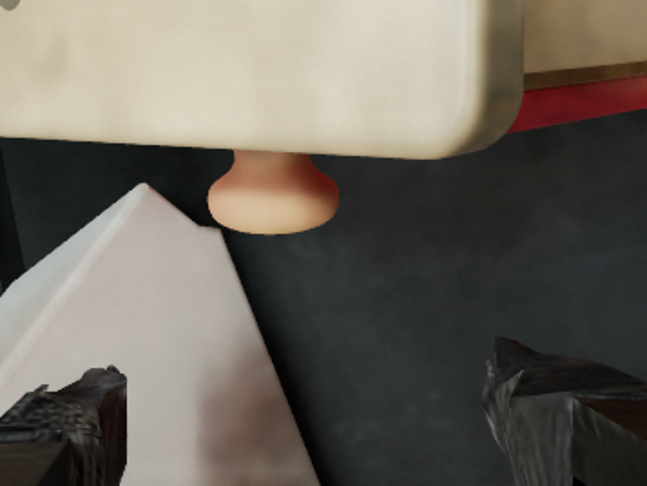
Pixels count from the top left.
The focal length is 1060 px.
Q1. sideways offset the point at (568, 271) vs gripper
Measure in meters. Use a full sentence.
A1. The lateral move that lines the hand up with the point at (568, 271) is 0.062 m right.

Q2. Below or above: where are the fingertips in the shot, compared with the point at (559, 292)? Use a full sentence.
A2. In the shot, the fingertips are below the point at (559, 292).

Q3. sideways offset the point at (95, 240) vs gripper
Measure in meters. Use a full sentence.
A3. The lateral move that lines the hand up with the point at (95, 240) is 0.039 m left.

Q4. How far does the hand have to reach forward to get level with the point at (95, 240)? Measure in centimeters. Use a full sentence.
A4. The axial distance from the jaws to the point at (95, 240) is 10.6 cm.

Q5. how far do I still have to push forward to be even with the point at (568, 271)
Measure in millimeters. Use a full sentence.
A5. Along the tool axis, the point at (568, 271) sits beyond the tool tip by 65 mm.

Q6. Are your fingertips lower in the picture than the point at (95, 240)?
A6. Yes.

